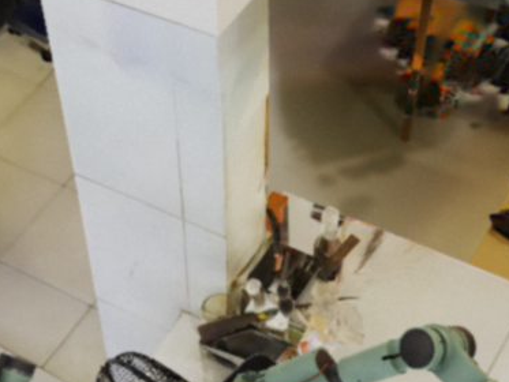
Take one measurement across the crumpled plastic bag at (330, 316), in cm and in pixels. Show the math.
Real span ≈ 10.0 cm
Endpoints: (329, 294), (332, 350)
Span in pixels = √((332 − 329)² + (350 − 294)²) = 56 px
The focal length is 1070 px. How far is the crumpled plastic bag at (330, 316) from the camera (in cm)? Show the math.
Distance = focal length × real span ÷ span in pixels = 1070 × 10.0 ÷ 56 = 191.1 cm
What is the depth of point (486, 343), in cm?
209.8
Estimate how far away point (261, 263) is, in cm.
209.7
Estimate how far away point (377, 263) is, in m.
2.246
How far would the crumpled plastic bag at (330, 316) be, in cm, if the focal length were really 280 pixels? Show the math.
Distance = focal length × real span ÷ span in pixels = 280 × 10.0 ÷ 56 = 50.0 cm
